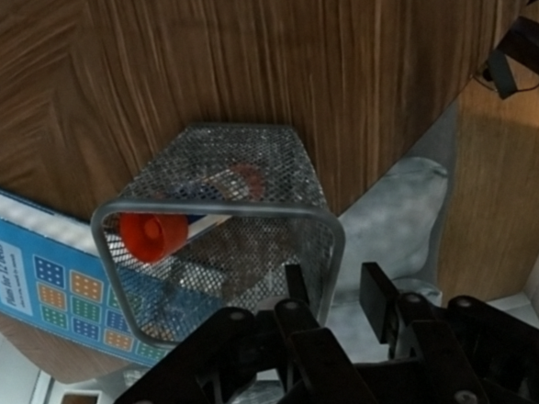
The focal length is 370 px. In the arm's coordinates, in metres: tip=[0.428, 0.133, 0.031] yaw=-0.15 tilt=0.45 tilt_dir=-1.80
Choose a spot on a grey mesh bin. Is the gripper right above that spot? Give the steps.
Grey mesh bin: at (318, 246)
Where the gripper would land: (313, 171)
Offset right in the picture ≈ -0.006 m
Offset up in the picture ≈ 0.012 m, after correcting for the viewing angle (in raw pixels, the point is below the landing spot)
Picture right, in the arm's axes = (cos(yaw), sin(yaw)) = (cos(-0.15), sin(-0.15)) = (0.989, -0.149)
Picture up, in the arm's axes = (-sin(yaw), cos(yaw)) = (0.149, 0.989)
Move = offset right · picture right + offset up · picture up = -0.006 · (0.989, -0.149) + 0.012 · (0.149, 0.989) = (-0.004, 0.013) m
Target = tip + move = (0.428, 0.133) + (-0.004, 0.013) = (0.424, 0.146) m
Length of the move = √((-0.004)² + 0.013²) = 0.014 m
Lined up (within 0.02 m)? 0.014 < 0.02, so yes
